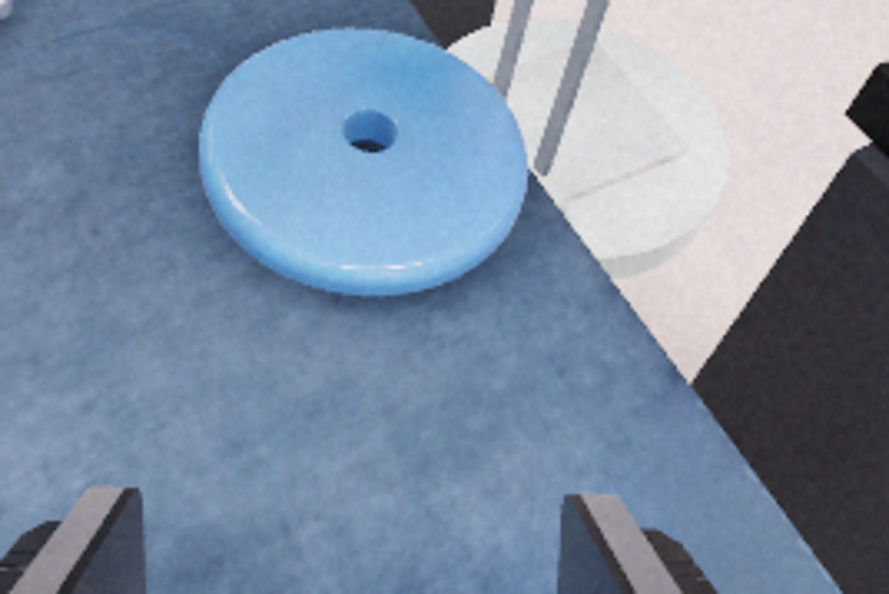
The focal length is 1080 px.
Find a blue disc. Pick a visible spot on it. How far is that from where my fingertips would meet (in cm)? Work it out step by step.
Where the fingertips would meet: pixel (350, 562), depth ≈ 15.1 cm
Blue disc: pixel (373, 243), depth ≈ 32.8 cm
Forward = object depth - fingertip depth = 32.8 - 15.1 = 17.7 cm
Right of the fingertips ≈ 0.6 cm
Down from the fingertips ≈ -5.7 cm
Distance = √(forward² + right² + down²) = √(17.7² + 0.6² + (-5.7)²) = 18.6 cm
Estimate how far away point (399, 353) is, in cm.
32.4
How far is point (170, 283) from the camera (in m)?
0.33
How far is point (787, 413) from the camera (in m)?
0.47
